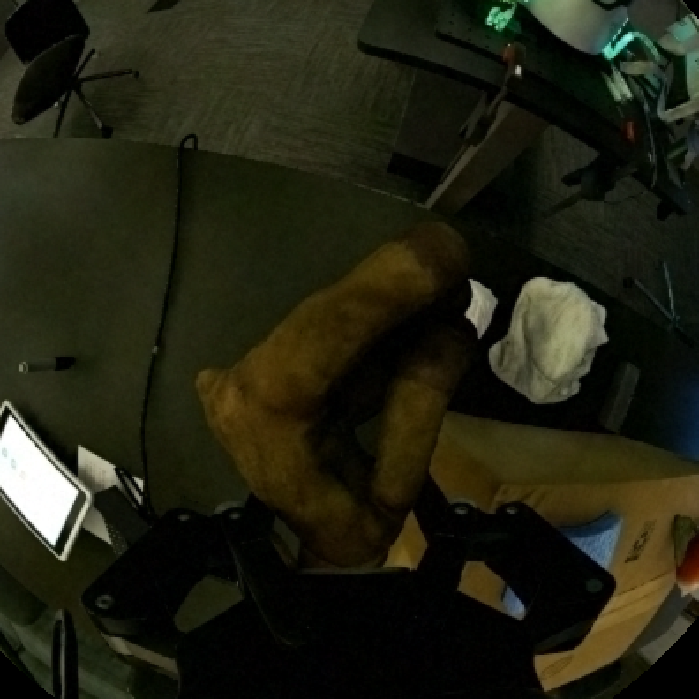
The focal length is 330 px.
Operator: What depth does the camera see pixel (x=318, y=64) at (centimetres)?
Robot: 109
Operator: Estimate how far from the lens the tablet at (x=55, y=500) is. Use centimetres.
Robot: 36
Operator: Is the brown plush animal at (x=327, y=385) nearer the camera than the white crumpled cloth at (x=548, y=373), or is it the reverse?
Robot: brown plush animal
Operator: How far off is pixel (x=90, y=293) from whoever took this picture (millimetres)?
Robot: 404
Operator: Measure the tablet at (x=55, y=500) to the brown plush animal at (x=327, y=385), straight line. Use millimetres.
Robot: 622
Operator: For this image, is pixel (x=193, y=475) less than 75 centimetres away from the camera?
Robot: Yes.
